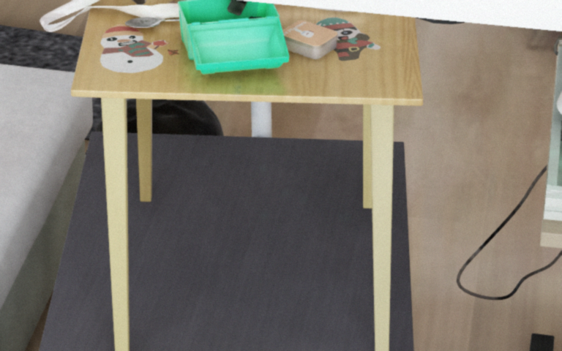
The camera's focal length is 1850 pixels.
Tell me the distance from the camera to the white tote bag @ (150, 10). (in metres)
2.79

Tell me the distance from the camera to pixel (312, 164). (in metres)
3.46

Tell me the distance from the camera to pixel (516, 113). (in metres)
4.50

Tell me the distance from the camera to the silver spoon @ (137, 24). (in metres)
2.78

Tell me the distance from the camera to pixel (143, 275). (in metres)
3.14

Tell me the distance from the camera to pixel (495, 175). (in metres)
4.26

